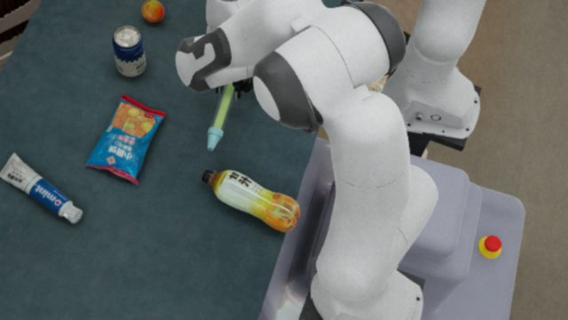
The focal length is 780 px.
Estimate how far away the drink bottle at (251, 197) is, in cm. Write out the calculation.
True size ~ 19.8 cm
Edges: (211, 177), (296, 219)
Apparent size = sqrt((296 - 211)**2 + (219 - 177)**2) = 95 px
Depth = focal length * true size / apparent size = 780 * 19.8 / 95 = 162.6 cm
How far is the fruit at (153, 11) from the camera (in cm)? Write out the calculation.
True size ~ 5.1 cm
Edges: (142, 11), (164, 11)
Apparent size = 164 - 142 = 22 px
Depth = focal length * true size / apparent size = 780 * 5.1 / 22 = 180.8 cm
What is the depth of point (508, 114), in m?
2.648
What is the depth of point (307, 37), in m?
1.013
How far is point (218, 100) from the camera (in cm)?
174.2
